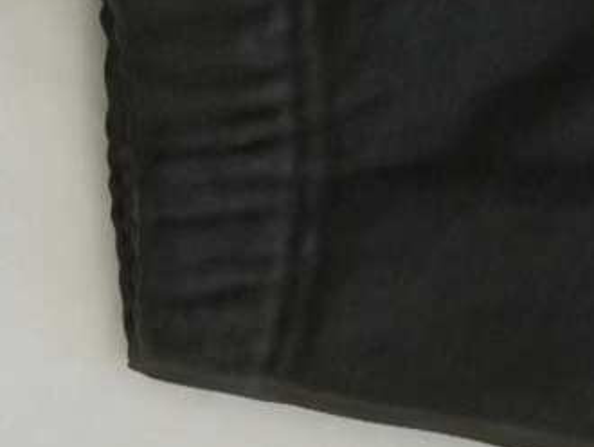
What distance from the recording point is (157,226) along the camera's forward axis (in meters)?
0.19

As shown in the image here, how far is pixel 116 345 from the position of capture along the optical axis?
223mm

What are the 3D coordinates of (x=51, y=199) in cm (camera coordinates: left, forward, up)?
(4.9, 19.9, 0.5)

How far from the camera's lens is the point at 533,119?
6.91 inches

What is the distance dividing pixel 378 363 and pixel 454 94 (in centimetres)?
6.5

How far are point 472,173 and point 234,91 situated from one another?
4.5 cm

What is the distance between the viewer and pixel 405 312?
0.20 metres

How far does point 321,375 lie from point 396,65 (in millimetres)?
75

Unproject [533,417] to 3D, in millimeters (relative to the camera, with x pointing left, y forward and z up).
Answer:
(-51, 220, -42)

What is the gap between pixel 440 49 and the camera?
16.8cm

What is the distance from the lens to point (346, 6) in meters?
0.16

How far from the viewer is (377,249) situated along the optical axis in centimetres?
19.3

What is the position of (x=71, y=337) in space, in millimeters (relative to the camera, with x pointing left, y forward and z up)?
(51, 223, -26)

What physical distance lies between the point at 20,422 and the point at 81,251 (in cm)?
6.0

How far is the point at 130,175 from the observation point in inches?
7.39

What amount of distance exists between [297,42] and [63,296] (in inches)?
3.27

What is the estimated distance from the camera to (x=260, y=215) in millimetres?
190
